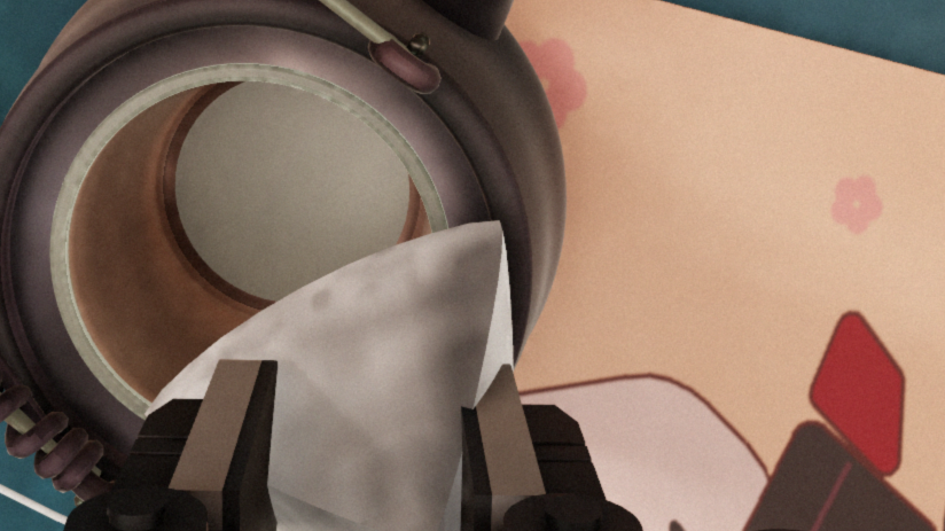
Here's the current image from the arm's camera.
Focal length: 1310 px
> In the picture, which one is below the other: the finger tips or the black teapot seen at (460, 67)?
the finger tips
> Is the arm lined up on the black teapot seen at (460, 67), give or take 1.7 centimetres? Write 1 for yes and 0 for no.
0
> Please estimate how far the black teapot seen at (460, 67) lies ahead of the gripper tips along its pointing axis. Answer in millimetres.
41 millimetres
